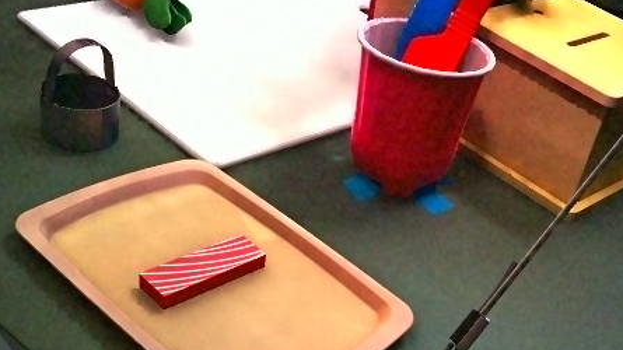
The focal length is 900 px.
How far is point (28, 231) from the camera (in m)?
0.54
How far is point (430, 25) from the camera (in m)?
0.67
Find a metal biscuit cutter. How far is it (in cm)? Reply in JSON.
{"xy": [94, 125], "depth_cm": 63.0}
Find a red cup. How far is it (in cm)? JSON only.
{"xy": [398, 102], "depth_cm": 62.8}
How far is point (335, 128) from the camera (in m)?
0.73
